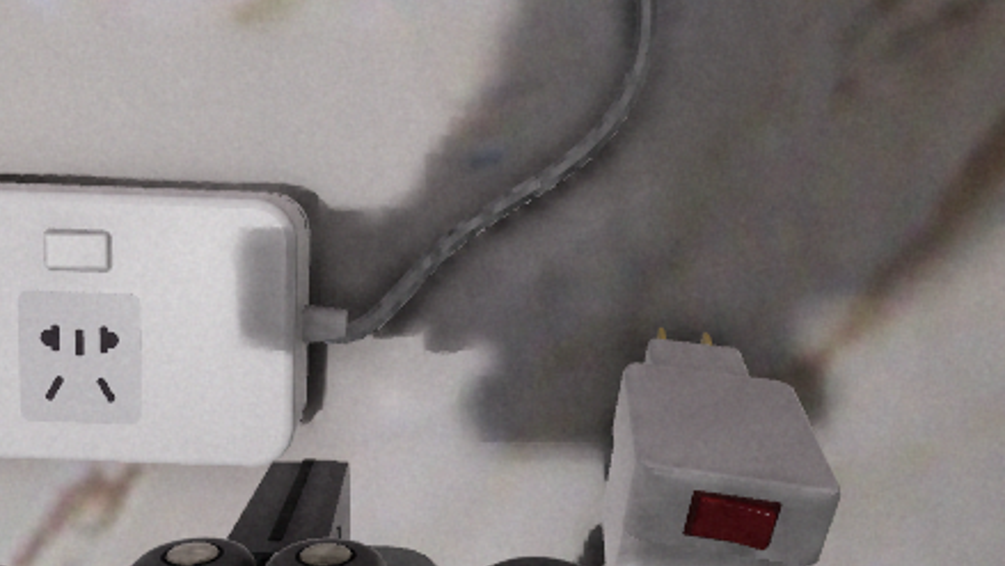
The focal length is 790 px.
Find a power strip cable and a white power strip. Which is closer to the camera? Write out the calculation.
Power strip cable: at (417, 278), depth ≈ 22.6 cm
White power strip: at (83, 335), depth ≈ 20.5 cm
Comparison: 20.5 < 22.6
Closer: white power strip
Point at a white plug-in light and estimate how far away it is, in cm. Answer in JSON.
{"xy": [708, 491], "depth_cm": 16.3}
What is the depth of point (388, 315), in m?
0.225
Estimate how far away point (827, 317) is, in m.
0.234
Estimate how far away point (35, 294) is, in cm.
20.4
